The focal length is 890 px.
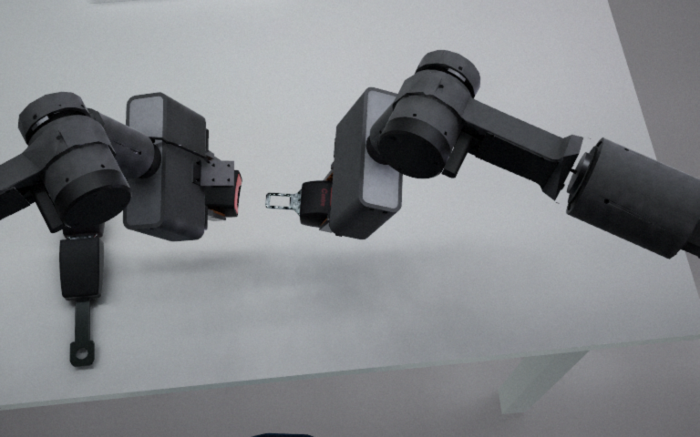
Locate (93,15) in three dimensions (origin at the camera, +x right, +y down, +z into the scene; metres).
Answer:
(-0.371, -0.294, 1.295)

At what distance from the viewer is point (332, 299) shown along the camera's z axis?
113.3cm

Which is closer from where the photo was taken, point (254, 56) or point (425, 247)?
point (425, 247)

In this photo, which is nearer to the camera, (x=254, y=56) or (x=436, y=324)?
(x=436, y=324)

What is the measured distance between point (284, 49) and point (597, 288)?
545 mm

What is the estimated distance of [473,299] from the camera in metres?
1.139

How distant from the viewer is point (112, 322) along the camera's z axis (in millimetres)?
1112

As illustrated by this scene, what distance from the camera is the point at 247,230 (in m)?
1.167

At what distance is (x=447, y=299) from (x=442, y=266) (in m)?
0.045

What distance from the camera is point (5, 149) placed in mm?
1203

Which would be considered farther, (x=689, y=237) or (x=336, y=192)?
(x=336, y=192)

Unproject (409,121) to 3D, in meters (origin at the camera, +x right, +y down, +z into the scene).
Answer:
(0.049, -0.079, 0.729)

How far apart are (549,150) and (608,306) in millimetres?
461

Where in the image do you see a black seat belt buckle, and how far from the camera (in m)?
(73,269), 1.106 m

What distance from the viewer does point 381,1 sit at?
1.321 metres

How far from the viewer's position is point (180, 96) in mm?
1245

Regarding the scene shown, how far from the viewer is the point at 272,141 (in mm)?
1221

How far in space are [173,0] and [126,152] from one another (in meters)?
0.561
